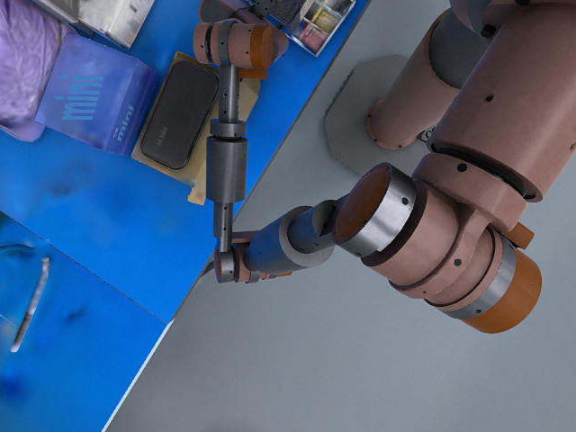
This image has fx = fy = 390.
Compared with the blue box located at (110, 119), the spot at pixel (408, 155) is farther from the lens by 0.785 metres.
Compared with the spot at pixel (301, 251), the black zipped tool case located at (200, 94) is farther from the lens by 0.366 metres.
Compared with the spot at pixel (423, 88), the spot at pixel (356, 85) is farther from the lens by 0.706 metres.
